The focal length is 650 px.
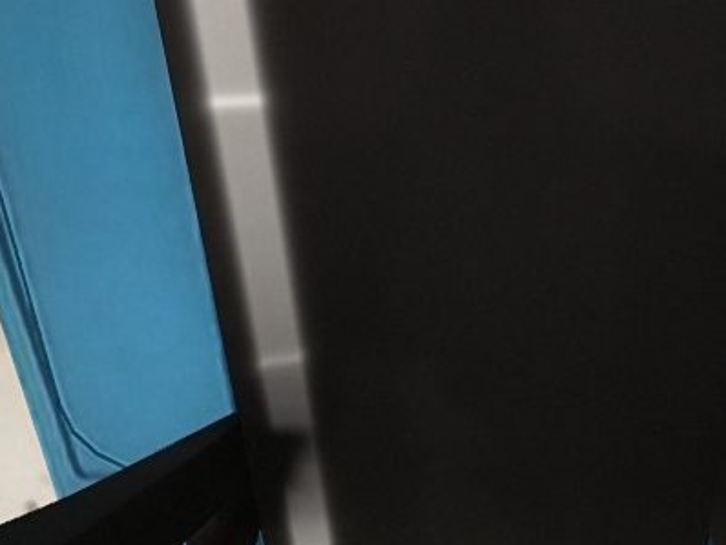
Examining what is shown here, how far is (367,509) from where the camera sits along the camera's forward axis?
0.10 metres

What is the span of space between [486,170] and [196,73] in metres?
0.03

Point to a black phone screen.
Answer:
(462, 329)

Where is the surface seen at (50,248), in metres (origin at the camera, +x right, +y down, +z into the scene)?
(-0.046, -0.004, 0.111)

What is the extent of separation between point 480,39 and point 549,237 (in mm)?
25

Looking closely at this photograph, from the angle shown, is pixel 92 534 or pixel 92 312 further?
pixel 92 312

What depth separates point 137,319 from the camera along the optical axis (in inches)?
4.45

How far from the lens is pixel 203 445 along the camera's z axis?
0.285 ft

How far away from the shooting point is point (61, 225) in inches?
4.27

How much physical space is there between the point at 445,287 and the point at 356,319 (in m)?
0.01

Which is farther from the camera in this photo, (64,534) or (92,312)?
(92,312)

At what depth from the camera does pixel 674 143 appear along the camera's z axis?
0.227 ft

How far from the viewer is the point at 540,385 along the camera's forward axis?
0.281 feet

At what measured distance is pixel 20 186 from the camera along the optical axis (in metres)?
0.11

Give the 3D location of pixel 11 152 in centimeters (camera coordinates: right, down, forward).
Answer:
(-4.8, -1.7, 10.5)

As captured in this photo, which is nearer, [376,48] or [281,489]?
[376,48]

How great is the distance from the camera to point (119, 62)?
0.316ft

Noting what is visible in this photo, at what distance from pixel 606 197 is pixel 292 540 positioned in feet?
0.23
